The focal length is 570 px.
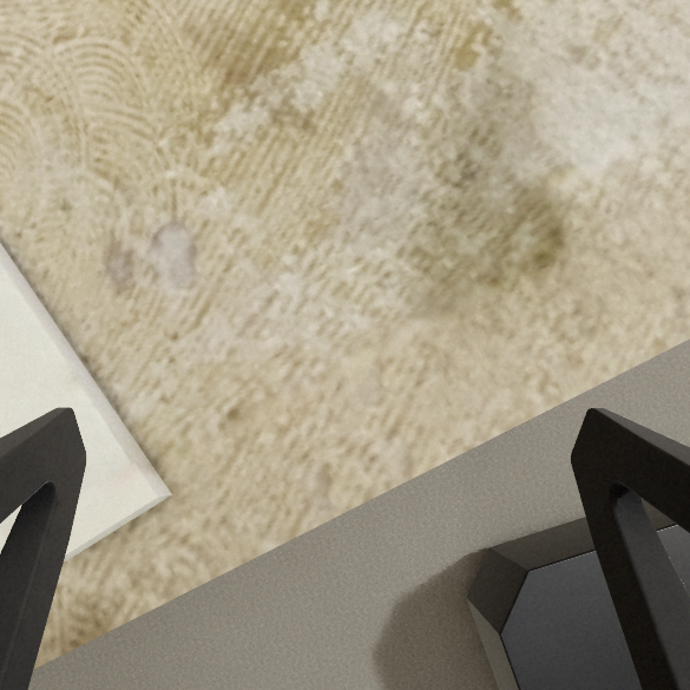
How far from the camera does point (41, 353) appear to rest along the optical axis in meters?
0.256

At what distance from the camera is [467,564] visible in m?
0.983

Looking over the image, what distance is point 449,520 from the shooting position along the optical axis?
0.998m

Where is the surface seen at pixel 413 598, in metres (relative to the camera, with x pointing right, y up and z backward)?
(0.115, -0.433, -0.972)

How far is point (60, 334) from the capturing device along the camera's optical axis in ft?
0.906

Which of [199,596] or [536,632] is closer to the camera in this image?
[536,632]

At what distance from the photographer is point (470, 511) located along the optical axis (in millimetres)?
1002

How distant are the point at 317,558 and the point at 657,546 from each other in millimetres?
952

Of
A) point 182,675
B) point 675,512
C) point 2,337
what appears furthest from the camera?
point 182,675

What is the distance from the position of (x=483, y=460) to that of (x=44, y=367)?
2.871ft

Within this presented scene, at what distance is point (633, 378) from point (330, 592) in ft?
2.130

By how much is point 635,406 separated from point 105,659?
1.024 metres

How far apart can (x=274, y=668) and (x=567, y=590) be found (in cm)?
51.4

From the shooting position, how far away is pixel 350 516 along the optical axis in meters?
1.001

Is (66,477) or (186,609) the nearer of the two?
(66,477)

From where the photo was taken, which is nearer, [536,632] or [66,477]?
[66,477]

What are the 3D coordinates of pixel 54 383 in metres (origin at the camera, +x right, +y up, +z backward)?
(-0.133, -0.018, -0.253)

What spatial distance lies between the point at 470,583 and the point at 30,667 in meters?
0.990

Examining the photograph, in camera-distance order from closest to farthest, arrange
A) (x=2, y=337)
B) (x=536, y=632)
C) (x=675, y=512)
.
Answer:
1. (x=675, y=512)
2. (x=2, y=337)
3. (x=536, y=632)

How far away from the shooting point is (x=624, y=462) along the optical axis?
0.333ft

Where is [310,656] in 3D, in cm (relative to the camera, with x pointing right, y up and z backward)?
(-5.9, -53.1, -95.3)

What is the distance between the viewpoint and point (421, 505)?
3.294 feet

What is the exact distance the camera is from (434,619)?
965mm
